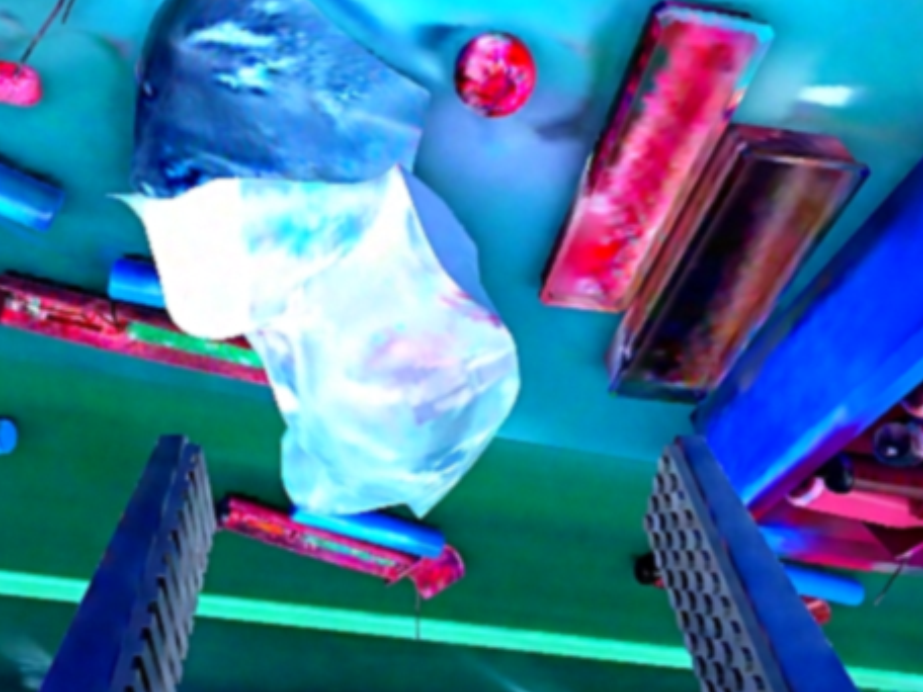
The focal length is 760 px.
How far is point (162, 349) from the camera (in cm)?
50.0
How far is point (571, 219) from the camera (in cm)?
41.9
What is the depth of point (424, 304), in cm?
37.6
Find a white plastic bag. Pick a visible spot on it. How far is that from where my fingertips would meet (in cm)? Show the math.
Where the fingertips would meet: at (426, 437), depth: about 15.3 cm
White plastic bag: at (375, 409), depth: about 37.3 cm
Forward = object depth - fingertip depth = 37.3 - 15.3 = 22.0 cm
Right of the fingertips: about -1.3 cm
Down from the fingertips: about 3.3 cm
Distance = sqrt(forward^2 + right^2 + down^2) = sqrt(22.0^2 + (-1.3)^2 + 3.3^2) = 22.3 cm
